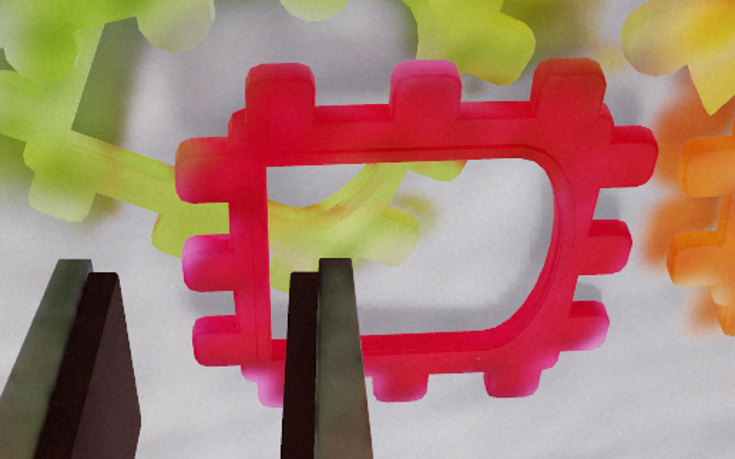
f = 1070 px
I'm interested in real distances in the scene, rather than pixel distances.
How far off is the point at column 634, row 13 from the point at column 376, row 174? Around 0.034 m.
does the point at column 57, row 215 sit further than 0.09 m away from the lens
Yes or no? Yes.
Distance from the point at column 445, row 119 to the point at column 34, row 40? Around 0.044 m, point to point.
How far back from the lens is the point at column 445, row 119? 0.117 m or so.
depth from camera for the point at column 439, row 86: Roughly 0.114 m from the viewpoint.
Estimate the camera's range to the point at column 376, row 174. 0.126 m, roughly.
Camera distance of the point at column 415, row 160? Approximately 0.120 m.
